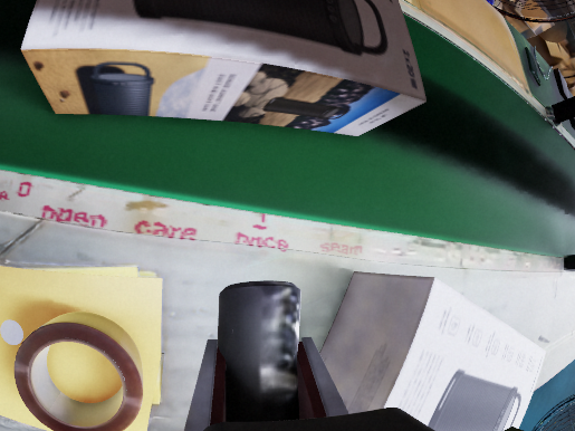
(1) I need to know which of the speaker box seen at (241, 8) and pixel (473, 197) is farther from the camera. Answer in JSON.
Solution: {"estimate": "pixel (473, 197)"}
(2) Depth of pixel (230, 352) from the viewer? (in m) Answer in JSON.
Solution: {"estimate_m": 0.093}
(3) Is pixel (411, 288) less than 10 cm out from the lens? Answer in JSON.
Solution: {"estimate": false}
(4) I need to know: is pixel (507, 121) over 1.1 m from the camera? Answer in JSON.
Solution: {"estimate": false}
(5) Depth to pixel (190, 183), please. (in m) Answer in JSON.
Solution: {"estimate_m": 0.316}
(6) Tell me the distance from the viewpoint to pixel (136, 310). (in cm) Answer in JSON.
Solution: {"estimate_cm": 26.7}
